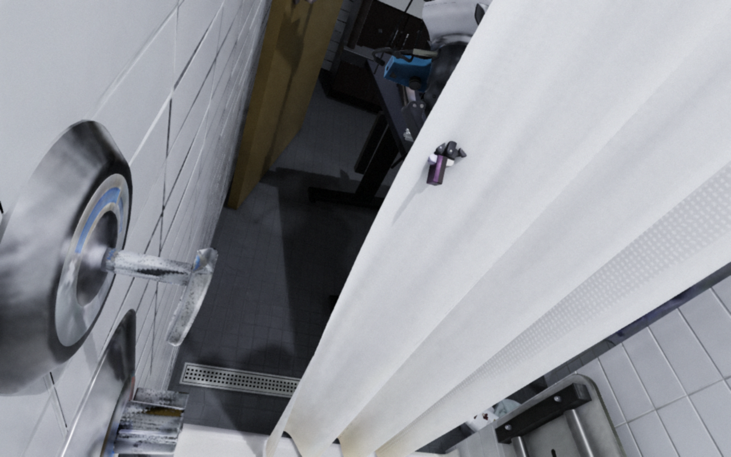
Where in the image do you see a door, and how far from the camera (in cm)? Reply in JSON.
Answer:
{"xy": [298, 25], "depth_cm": 149.3}

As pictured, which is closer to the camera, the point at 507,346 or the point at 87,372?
the point at 87,372

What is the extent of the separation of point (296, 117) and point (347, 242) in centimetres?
74.9

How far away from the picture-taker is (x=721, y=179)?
59.7 cm

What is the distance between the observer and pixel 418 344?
2.552ft

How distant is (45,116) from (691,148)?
0.63 meters

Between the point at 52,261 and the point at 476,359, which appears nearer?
the point at 52,261

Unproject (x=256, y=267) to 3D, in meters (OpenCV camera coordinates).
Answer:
(-0.449, 0.158, 1.711)

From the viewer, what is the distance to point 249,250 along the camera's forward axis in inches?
69.09

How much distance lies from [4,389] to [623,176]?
653mm

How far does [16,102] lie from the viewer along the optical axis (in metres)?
0.14

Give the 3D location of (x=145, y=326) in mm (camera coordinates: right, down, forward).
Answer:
(-280, 125, 530)

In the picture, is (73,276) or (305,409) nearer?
(73,276)

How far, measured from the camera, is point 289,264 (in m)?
1.78

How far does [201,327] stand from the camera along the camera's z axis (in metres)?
1.45

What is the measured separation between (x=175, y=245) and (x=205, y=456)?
865 millimetres

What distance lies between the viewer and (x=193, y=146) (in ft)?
1.83

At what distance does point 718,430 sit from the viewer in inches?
29.01
